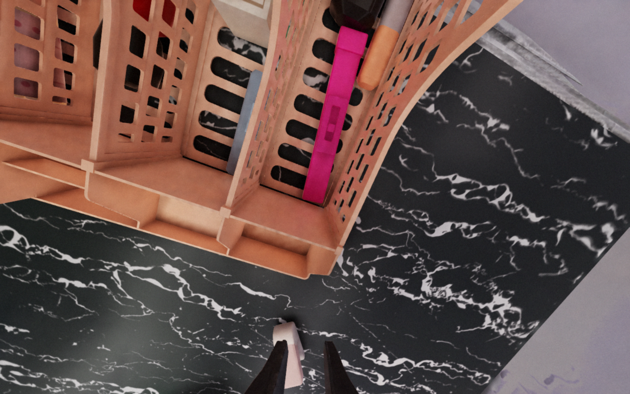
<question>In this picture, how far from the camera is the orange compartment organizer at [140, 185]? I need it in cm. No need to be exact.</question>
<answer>12</answer>
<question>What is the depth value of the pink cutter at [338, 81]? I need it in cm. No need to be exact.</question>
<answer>17</answer>
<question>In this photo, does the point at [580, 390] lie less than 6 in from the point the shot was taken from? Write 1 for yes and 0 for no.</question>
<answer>0</answer>
